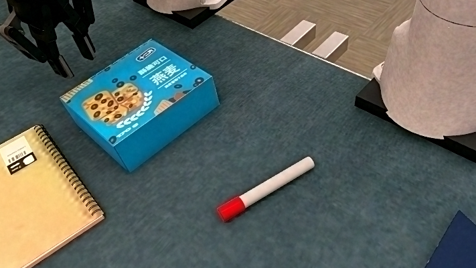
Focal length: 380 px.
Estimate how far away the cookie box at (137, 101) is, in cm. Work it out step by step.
Physical span: about 16.9 cm
Opposite edges: (91, 137), (190, 62)
Apparent span = sqrt((190 - 91)^2 + (137 - 62)^2) = 124 px
Distance from the camera = focal length * physical span / apparent span = 380 * 16.9 / 124 = 51.8 cm
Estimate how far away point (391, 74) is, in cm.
48.5
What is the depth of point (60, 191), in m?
0.486
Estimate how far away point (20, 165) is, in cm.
51.9
